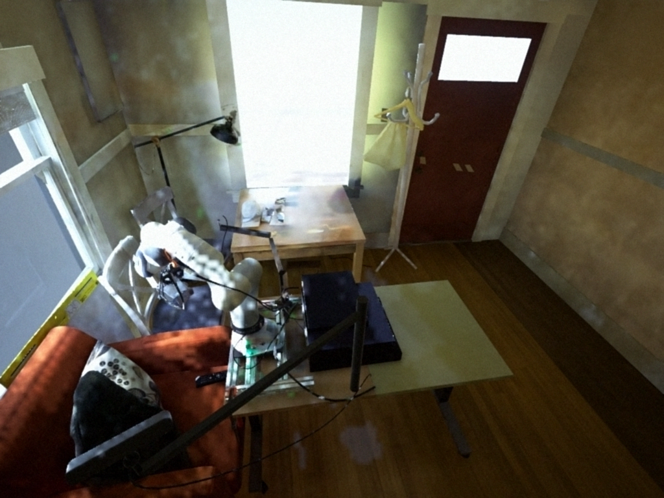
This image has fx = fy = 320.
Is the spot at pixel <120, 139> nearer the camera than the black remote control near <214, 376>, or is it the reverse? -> The black remote control near <214, 376> is closer to the camera.
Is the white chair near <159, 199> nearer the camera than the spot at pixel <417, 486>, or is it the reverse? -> The spot at pixel <417, 486> is closer to the camera.
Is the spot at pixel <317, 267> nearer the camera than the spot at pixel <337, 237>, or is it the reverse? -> The spot at pixel <337, 237> is closer to the camera.
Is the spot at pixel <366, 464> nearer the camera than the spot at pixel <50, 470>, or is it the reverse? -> The spot at pixel <50, 470> is closer to the camera.
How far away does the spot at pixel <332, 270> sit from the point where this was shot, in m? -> Roughly 3.15 m.
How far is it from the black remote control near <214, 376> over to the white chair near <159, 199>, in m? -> That's roughly 1.42 m.
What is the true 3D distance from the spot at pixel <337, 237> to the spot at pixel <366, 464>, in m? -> About 1.36 m, straight-line.
